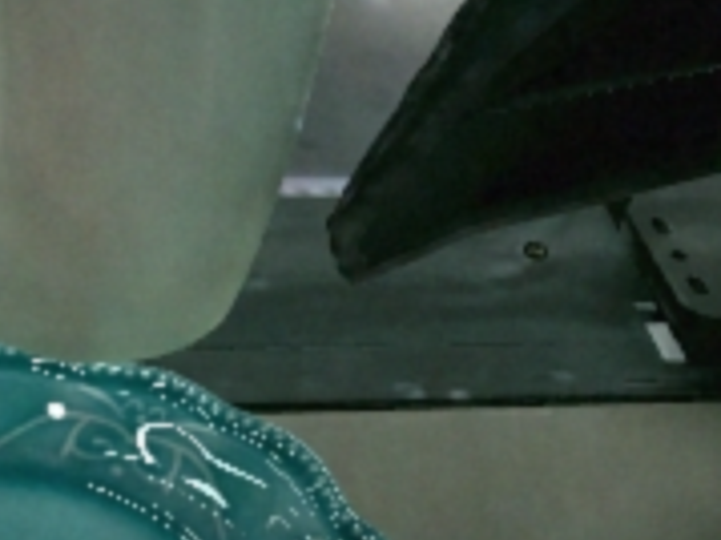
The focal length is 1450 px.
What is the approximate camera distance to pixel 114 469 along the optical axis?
377 mm

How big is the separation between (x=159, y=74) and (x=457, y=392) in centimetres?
28.6

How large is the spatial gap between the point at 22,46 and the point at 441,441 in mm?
283

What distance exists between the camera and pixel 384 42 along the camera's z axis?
2.210ft

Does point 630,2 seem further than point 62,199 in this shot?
Yes

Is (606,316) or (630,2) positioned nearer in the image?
(630,2)

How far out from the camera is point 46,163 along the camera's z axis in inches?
8.65

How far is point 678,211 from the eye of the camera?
1.790ft

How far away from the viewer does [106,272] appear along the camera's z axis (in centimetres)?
23.5

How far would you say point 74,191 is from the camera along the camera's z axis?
223mm

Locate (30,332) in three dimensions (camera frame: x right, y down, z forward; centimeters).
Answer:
(-5.7, 1.1, 24.7)

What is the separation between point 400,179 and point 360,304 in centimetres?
28.2

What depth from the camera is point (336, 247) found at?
236 mm

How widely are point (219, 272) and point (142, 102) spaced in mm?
44

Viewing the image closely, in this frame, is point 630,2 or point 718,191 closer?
point 630,2

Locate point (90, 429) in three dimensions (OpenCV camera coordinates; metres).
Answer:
(-0.072, 0.042, 0.382)

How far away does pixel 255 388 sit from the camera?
46.8 cm

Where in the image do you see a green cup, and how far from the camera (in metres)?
(62,54), 0.207 metres
